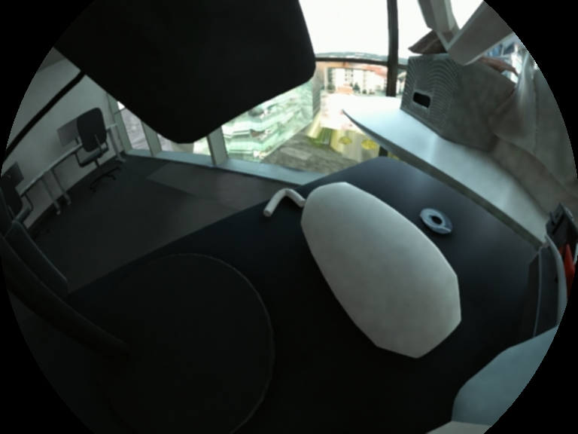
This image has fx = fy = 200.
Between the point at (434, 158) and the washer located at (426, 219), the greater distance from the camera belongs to the point at (434, 158).
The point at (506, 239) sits 9 centimetres from the camera.
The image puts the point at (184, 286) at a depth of 8 centimetres.
